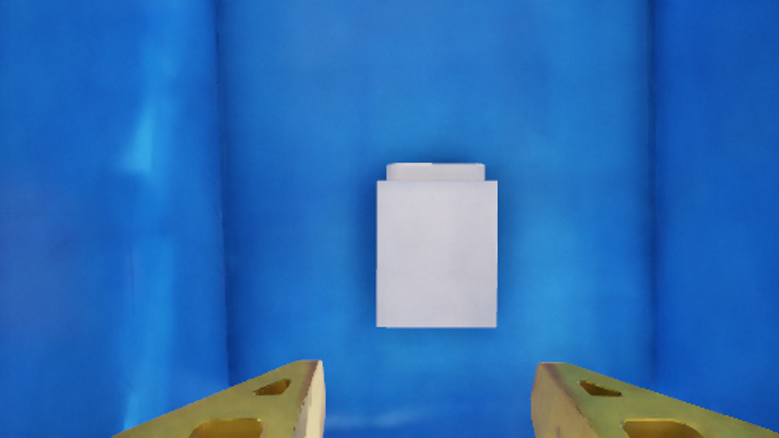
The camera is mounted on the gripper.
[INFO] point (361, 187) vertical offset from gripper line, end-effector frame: up: 0.01 meters
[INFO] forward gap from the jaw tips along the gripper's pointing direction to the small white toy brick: 0.05 meters
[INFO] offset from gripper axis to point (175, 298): left: 0.06 meters, then up: 0.00 meters
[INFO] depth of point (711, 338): 0.13 meters
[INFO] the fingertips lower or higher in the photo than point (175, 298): lower
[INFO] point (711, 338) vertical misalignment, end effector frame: down: 0.01 meters
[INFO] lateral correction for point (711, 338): right: 0.07 meters
